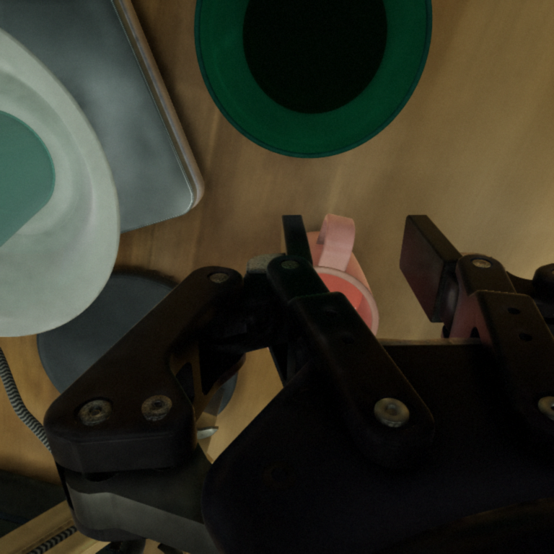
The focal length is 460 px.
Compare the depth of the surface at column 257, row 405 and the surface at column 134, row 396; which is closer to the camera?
The surface at column 134, row 396 is nearer the lens.
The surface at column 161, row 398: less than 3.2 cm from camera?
no
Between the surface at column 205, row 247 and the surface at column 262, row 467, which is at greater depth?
The surface at column 205, row 247 is further away.
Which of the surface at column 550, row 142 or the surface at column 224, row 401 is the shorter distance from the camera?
It looks like the surface at column 550, row 142 is nearer.
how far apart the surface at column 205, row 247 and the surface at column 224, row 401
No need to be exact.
12 cm or so.
